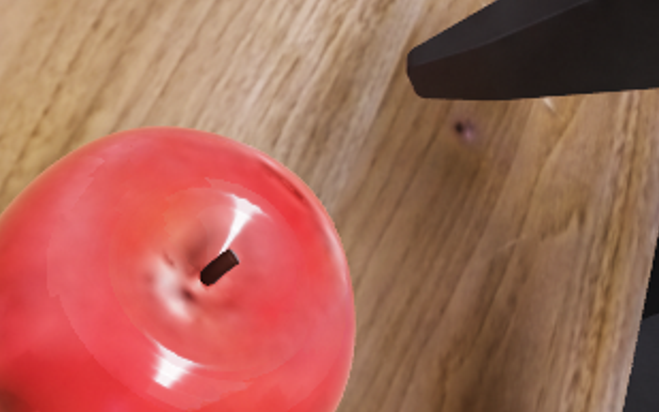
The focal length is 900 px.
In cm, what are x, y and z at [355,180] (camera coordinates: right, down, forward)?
(0.7, -0.7, 25.8)

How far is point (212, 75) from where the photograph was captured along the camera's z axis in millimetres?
251

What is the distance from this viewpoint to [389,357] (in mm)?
240

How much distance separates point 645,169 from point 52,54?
199mm

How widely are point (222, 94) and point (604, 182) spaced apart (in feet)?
0.441

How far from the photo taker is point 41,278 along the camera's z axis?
14.0 centimetres

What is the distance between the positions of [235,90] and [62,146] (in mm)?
51

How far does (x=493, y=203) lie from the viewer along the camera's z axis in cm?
27.8

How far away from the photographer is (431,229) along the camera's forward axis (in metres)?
0.263

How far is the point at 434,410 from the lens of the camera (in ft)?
0.785

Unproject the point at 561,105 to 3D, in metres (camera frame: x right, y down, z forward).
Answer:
(0.079, -0.034, 0.309)

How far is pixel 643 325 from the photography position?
0.703 meters

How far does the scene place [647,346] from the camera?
72.5 cm
